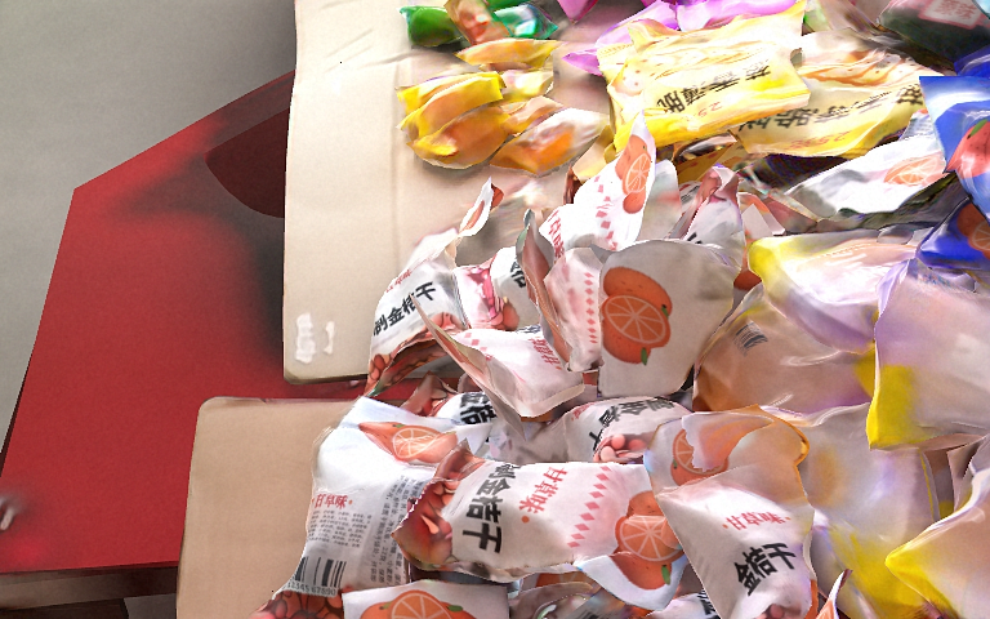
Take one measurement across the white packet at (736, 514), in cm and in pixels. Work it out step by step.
Real span ≈ 6.9 cm
Opposite edges: (666, 520), (813, 509)
Apparent span = sqrt((813 - 666)^2 + (520 - 509)^2) = 147 px
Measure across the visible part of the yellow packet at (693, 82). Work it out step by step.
Real span ≈ 10.3 cm
Opposite edges: (615, 101), (790, 60)
Apparent span = sqrt((790 - 615)^2 + (101 - 60)^2) = 180 px
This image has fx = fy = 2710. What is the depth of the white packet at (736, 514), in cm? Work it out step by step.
Distance from the camera = focal length * real span / apparent span = 2710 * 6.9 / 147 = 127.2 cm
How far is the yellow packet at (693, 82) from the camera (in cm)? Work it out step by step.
Distance from the camera = focal length * real span / apparent span = 2710 * 10.3 / 180 = 155.1 cm
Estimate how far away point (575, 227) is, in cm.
137.7
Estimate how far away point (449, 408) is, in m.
1.37
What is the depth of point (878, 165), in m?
1.44
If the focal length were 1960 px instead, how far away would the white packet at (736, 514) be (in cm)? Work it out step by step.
Distance from the camera = focal length * real span / apparent span = 1960 * 6.9 / 147 = 92.0 cm
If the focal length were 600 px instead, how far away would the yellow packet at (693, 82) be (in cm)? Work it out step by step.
Distance from the camera = focal length * real span / apparent span = 600 * 10.3 / 180 = 34.3 cm
